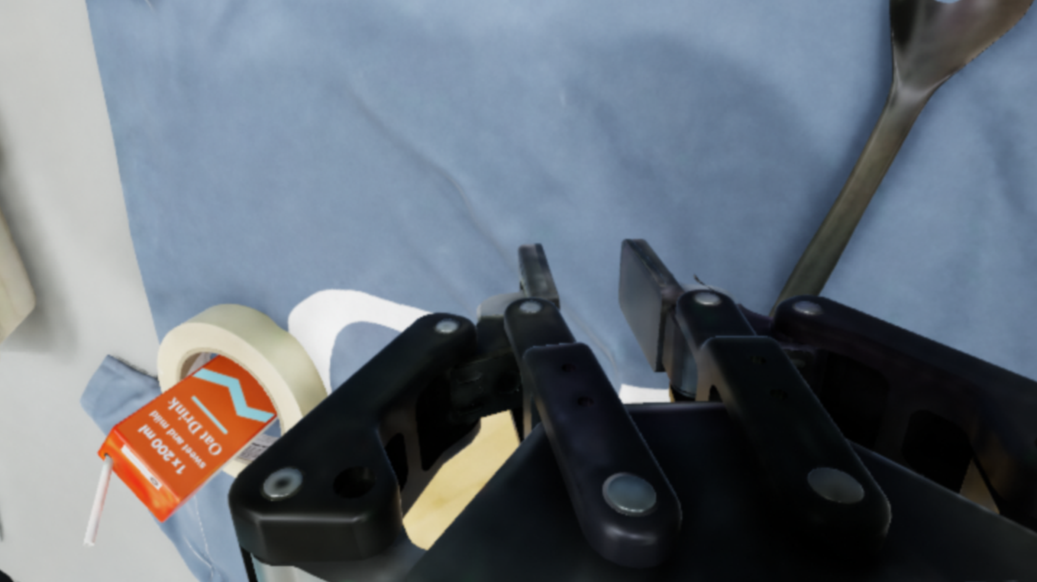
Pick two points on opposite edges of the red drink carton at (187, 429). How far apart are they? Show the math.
Real span: about 5.2 cm
Opposite edges: (158, 396), (224, 469)
Span in the image = sqrt((224 - 158)^2 + (469 - 396)^2) = 98 px
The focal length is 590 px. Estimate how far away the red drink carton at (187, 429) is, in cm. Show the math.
Distance = focal length * real span / span in the image = 590 * 5.2 / 98 = 31.3 cm
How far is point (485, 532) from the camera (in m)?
0.08
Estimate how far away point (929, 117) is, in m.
0.18
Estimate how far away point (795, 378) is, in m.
0.09
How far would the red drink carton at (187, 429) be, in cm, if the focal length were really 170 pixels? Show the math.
Distance = focal length * real span / span in the image = 170 * 5.2 / 98 = 9.0 cm
